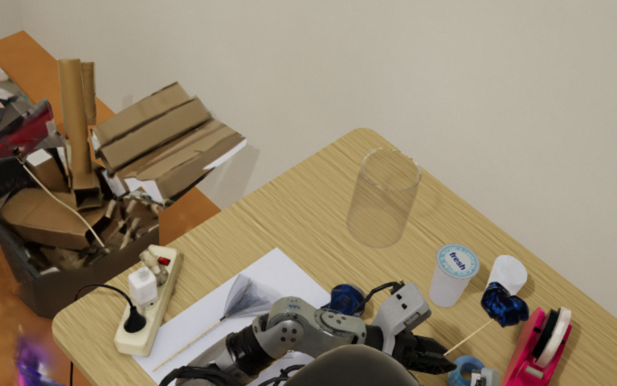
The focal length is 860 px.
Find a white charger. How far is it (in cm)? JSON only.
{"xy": [140, 294], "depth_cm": 127.0}
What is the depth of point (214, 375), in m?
1.06
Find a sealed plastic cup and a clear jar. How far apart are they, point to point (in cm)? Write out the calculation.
Sealed plastic cup: pixel (447, 269), depth ≈ 134.5 cm
Clear jar: pixel (385, 185), depth ≈ 150.7 cm
Difference in the image plane ≈ 15.7 cm
Depth difference = 150.7 - 134.5 = 16.2 cm
Distance = √(difference in the image plane² + depth difference²) = √(15.7² + 16.2²) = 22.6 cm
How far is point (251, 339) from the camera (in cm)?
105.8
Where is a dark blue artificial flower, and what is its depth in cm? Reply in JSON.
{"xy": [505, 310], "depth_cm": 110.1}
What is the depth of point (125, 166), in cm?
198.5
